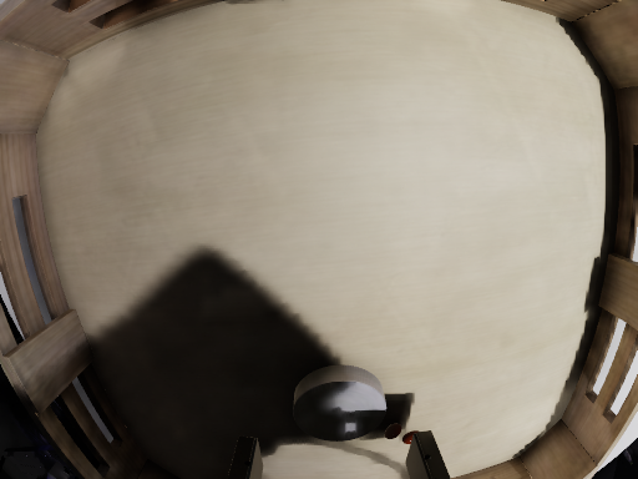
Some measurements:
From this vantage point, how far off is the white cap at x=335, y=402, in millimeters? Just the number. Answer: 110
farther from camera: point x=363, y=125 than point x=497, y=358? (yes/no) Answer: no
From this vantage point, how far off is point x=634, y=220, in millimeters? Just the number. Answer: 90
